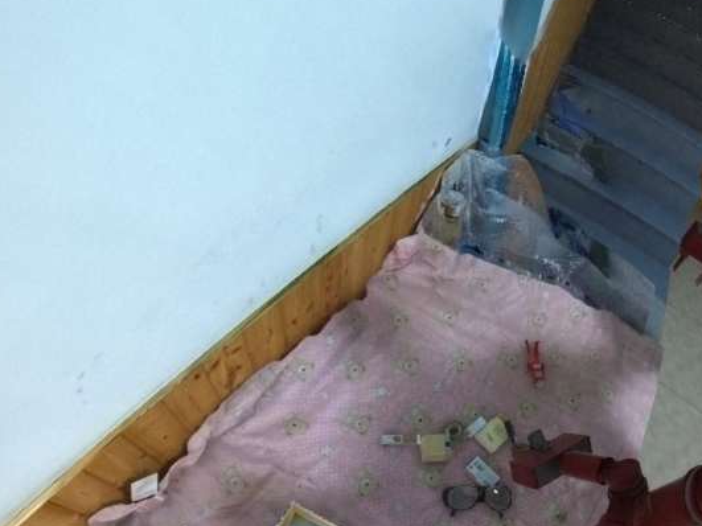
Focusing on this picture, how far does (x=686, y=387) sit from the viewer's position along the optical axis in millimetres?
1416

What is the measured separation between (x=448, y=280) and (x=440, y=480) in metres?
0.535

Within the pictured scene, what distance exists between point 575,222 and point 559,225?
0.063 metres

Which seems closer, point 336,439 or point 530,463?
point 530,463

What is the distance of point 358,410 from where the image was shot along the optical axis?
2.643 feet

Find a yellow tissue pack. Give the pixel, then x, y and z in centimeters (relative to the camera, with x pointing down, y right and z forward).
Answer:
[488, 436], at (36.0, 28.8, 74.5)

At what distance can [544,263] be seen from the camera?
110.0cm

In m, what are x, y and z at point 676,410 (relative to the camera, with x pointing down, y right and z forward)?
(0.672, 1.525, 1.340)

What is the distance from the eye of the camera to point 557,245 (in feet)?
3.700

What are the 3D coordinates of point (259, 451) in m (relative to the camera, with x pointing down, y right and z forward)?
(0.374, -0.182, 0.720)

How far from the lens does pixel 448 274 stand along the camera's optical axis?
106.1cm

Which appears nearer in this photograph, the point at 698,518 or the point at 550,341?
the point at 698,518

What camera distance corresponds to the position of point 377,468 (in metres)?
0.717

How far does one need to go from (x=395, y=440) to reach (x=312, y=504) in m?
0.211

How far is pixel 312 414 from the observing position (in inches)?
30.78

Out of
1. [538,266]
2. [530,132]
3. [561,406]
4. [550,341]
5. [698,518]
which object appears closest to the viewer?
[698,518]

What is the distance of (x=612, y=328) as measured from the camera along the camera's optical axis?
969mm

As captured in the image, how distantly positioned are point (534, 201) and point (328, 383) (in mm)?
868
